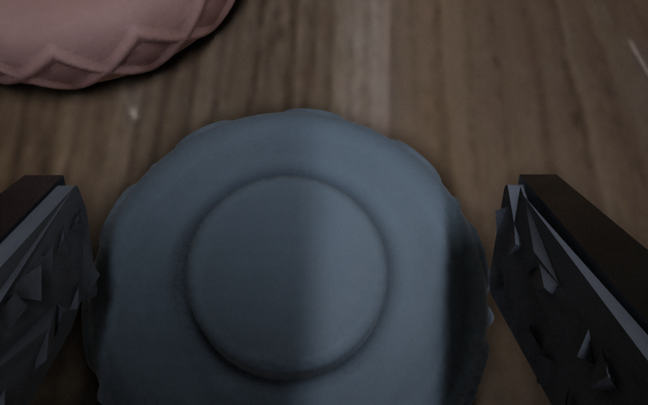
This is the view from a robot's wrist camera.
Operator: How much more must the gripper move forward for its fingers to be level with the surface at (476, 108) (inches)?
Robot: ~1.8 inches.
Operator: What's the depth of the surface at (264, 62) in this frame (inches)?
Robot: ~4.5 inches.
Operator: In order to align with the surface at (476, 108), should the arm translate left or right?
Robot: Right.
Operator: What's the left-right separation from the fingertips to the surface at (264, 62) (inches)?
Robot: Left 0.3 inches.
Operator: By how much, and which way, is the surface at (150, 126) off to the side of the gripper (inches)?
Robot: Left 1.1 inches.
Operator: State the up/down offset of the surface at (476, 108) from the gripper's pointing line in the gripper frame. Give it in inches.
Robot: Up 0.1 inches.
